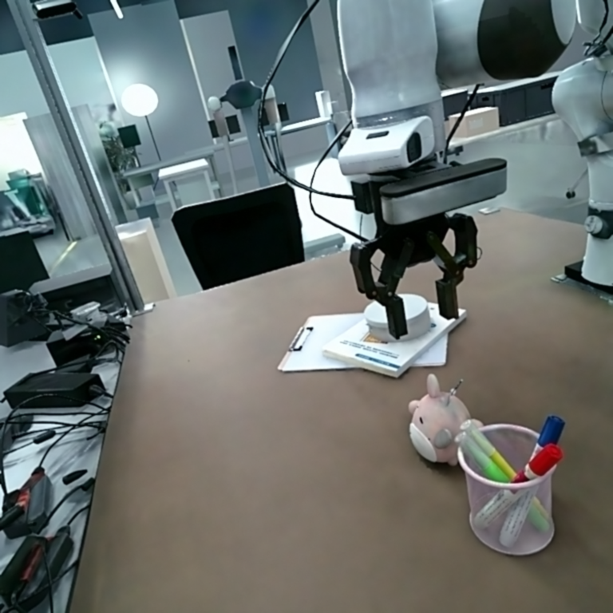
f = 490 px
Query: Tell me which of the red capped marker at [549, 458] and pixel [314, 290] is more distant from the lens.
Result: Pixel [314, 290]
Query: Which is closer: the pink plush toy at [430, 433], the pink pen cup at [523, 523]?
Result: The pink pen cup
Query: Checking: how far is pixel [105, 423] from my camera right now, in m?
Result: About 0.873 m
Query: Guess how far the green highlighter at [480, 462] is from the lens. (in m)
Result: About 0.491 m
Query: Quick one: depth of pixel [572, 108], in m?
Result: About 0.858 m
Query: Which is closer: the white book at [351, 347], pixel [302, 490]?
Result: Pixel [302, 490]
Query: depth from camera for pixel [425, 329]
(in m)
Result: About 0.886 m
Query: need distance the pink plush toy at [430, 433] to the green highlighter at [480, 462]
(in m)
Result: About 0.098 m
